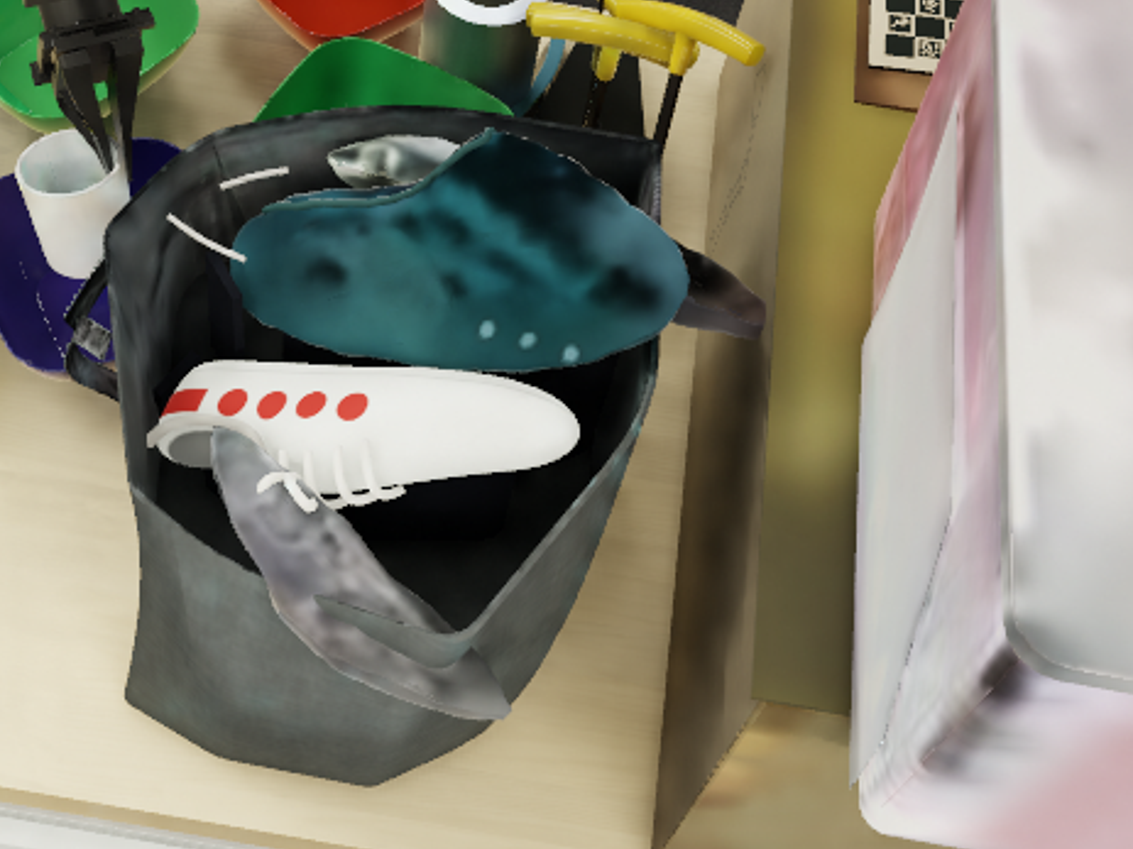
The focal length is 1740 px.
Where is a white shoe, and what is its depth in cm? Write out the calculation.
Location: (375, 448)
Edge pixels: (360, 503), (365, 367)
Apparent size = sqrt((365 - 360)**2 + (503 - 367)**2) = 136 px
Actual size ~ 8.7 cm
Distance = focal length * actual size / apparent size = 1740 * 8.7 / 136 = 111.3 cm
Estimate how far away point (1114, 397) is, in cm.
71.8
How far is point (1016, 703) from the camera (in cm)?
70.0
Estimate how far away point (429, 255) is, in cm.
107.4
